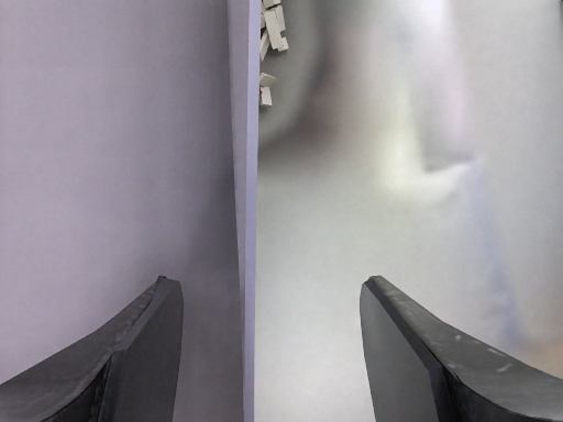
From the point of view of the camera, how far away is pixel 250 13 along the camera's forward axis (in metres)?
0.082

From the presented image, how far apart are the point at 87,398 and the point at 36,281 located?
83 mm

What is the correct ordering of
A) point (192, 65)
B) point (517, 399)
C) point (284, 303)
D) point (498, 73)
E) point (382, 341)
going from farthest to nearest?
point (284, 303) → point (498, 73) → point (192, 65) → point (382, 341) → point (517, 399)

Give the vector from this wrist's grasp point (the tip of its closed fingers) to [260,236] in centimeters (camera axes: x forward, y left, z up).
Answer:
(15.7, 0.8, 0.2)

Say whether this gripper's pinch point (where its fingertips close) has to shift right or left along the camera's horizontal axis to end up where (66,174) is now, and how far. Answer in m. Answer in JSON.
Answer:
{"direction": "left", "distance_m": 0.050}

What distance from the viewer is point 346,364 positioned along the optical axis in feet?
1.064

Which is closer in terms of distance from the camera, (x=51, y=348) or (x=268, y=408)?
(x=51, y=348)

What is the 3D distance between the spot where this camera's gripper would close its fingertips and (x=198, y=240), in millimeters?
24

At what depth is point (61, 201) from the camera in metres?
0.150

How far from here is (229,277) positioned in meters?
0.160

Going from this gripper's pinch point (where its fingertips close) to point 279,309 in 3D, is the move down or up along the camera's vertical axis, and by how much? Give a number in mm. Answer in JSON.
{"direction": "down", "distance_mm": 36}

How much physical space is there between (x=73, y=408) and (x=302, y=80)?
22.4 cm

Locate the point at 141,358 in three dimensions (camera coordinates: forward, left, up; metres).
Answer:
(0.102, 0.024, -0.025)

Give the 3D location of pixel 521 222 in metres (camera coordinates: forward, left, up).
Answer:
(0.307, -0.124, -0.006)

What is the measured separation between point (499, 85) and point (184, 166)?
0.635ft

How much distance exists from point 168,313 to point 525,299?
247 millimetres

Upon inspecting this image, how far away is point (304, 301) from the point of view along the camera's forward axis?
31.2 cm

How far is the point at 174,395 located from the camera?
0.135 meters

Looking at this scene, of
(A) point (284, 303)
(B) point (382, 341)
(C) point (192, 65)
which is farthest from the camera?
(A) point (284, 303)

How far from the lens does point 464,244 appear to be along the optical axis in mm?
309

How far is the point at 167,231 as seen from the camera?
15.4 centimetres

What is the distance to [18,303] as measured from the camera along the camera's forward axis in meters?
0.157

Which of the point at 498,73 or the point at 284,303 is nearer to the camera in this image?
the point at 498,73

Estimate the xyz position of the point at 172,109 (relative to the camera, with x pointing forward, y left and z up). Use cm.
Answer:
(14.6, 2.7, 2.5)

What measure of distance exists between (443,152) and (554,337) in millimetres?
126

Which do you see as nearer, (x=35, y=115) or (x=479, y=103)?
(x=35, y=115)
